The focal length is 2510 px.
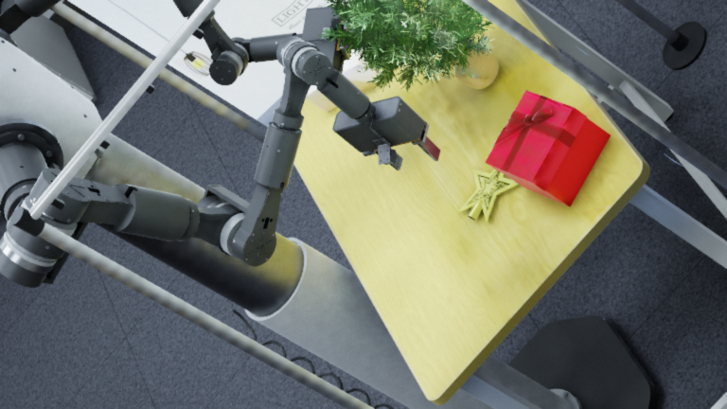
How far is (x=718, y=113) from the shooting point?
5430mm

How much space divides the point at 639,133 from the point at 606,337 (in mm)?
529

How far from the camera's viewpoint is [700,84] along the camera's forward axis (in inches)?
217.28

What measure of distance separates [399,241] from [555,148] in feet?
1.607

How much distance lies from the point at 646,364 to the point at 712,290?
21.0 centimetres

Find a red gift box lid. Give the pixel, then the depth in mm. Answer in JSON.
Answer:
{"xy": [546, 131], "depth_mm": 4427}

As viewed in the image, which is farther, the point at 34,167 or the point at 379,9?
the point at 379,9

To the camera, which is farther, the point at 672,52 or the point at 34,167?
the point at 672,52

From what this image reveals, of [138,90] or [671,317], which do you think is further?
[671,317]

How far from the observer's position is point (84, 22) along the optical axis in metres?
5.093

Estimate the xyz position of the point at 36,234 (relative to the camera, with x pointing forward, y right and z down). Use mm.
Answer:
(3949, -515, 47)

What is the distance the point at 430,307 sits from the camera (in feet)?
15.136

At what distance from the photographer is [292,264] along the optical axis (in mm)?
4800

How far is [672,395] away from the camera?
513.7 cm

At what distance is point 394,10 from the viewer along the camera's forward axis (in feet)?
14.986

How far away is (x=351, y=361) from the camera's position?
493.3 cm

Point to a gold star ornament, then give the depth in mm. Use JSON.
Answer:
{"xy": [497, 175], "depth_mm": 4637}

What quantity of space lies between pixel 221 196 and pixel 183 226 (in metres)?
0.155

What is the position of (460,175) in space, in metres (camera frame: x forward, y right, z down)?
(4.730, 0.183, -0.054)
